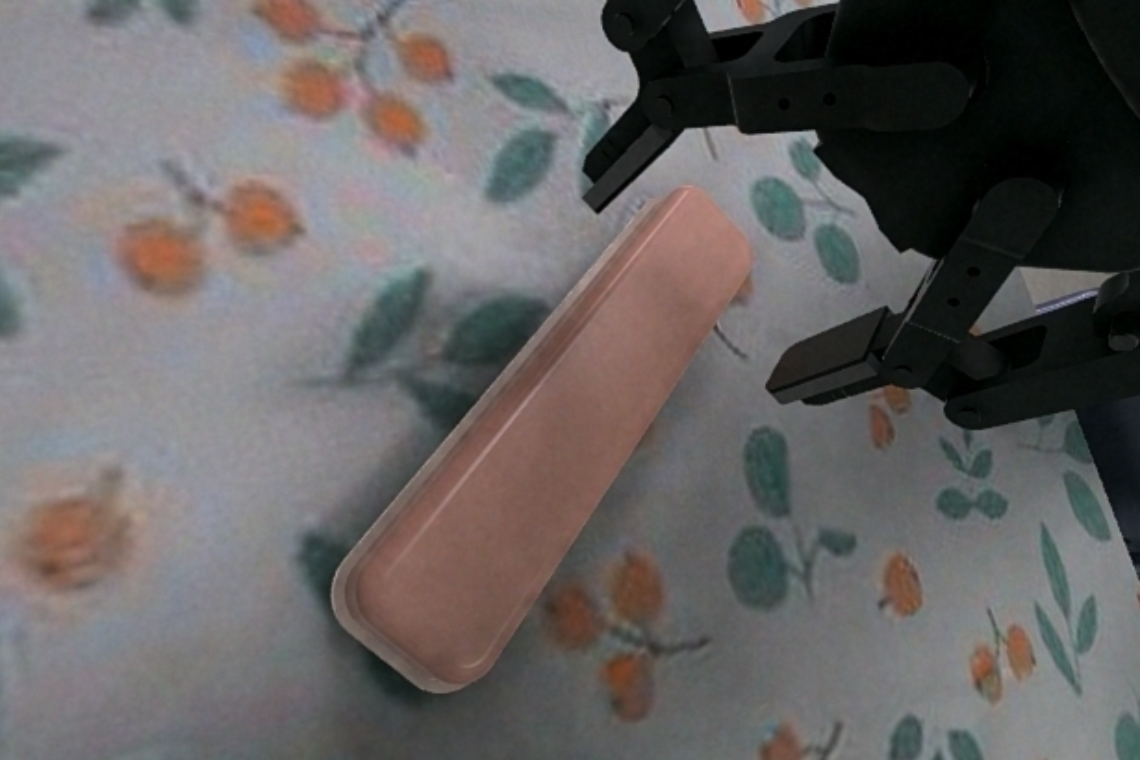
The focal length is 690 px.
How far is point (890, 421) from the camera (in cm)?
31.7
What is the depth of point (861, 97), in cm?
12.9
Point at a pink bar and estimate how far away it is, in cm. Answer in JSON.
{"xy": [516, 492], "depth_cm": 19.1}
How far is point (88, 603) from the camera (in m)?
0.161
